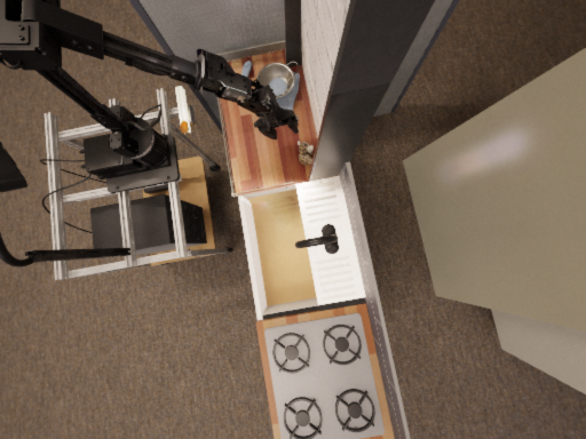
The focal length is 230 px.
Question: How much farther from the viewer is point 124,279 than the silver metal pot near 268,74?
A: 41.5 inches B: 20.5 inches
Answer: B

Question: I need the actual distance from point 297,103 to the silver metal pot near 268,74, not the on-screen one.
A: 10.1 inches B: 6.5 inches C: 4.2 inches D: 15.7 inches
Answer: C

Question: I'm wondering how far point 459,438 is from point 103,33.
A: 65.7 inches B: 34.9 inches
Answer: A

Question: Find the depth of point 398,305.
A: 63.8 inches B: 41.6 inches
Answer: B

